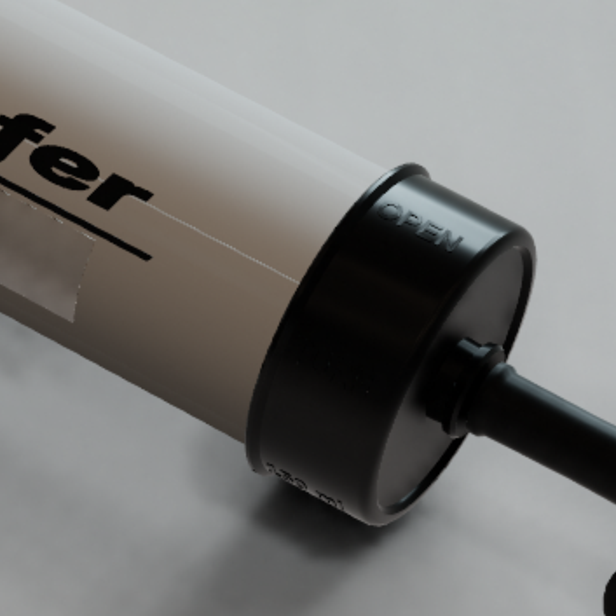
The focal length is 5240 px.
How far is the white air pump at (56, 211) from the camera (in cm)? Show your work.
True span ~ 3.5 cm
Edge pixels: (6, 315), (139, 42)
Span in the image = sqrt((139 - 6)**2 + (315 - 42)**2) = 304 px
Depth = focal length * true span / span in the image = 5240 * 3.5 / 304 = 60.3 cm
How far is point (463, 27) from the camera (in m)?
0.672
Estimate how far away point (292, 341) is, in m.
0.571
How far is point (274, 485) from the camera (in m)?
0.596
